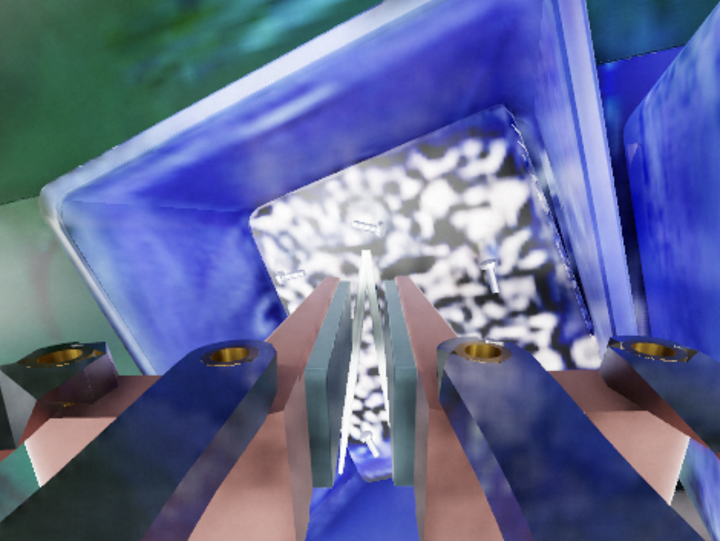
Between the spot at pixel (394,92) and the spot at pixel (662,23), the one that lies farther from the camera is the spot at pixel (662,23).
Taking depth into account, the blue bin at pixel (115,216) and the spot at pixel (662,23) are 157 mm apart.
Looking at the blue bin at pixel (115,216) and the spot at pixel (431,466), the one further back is the blue bin at pixel (115,216).
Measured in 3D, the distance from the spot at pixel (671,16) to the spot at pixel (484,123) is 55 mm.
